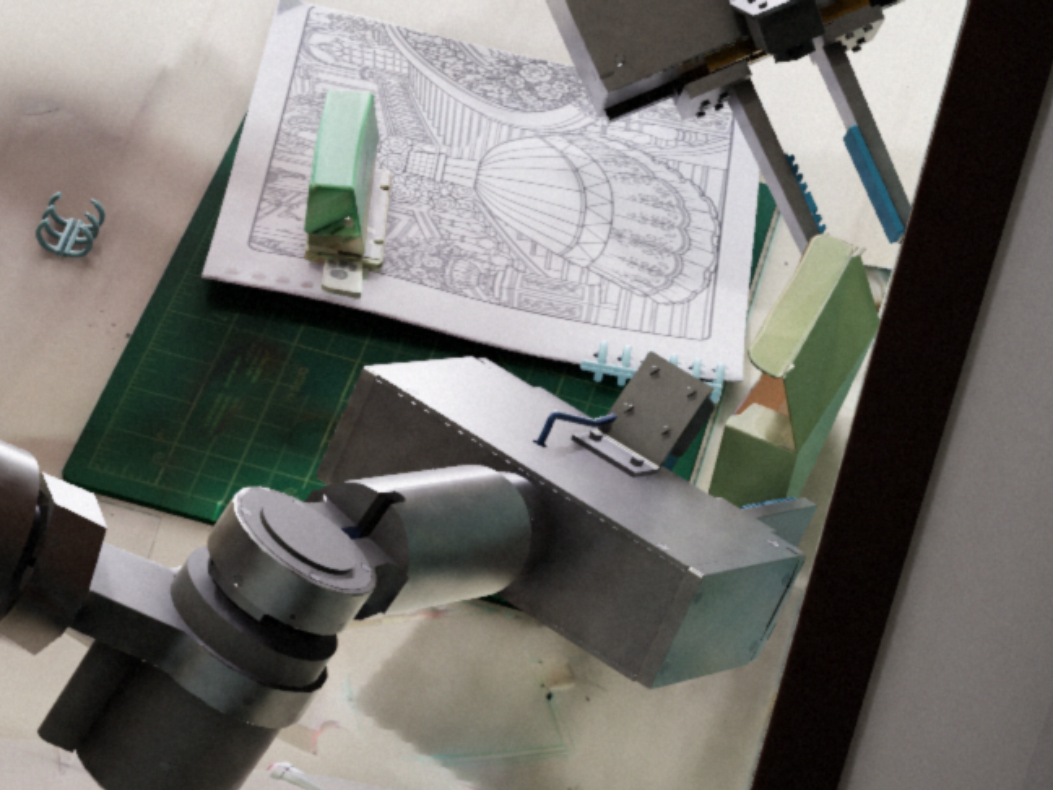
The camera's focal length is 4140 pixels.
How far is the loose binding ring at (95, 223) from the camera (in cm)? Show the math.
Actual span ≈ 2.3 cm
Opposite edges: (44, 213), (97, 237)
Apparent span = sqrt((97 - 44)^2 + (237 - 213)^2) = 58 px
Distance = focal length * actual span / apparent span = 4140 * 2.3 / 58 = 164.2 cm
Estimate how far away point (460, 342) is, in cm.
161.1
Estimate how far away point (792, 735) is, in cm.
100.1
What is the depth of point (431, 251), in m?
1.645
